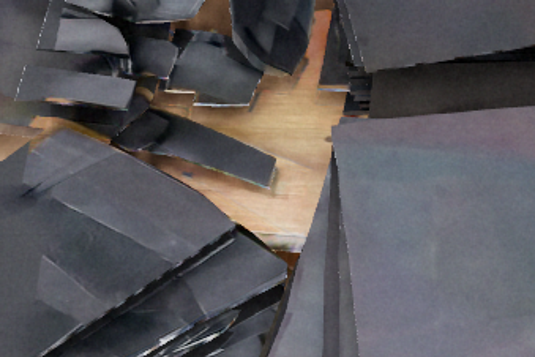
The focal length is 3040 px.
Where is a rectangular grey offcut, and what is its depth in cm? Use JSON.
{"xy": [87, 86], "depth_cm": 175.9}
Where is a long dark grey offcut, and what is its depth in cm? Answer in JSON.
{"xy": [213, 146], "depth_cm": 176.6}
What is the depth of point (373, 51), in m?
1.72
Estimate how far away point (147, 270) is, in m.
1.65
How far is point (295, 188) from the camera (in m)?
1.75
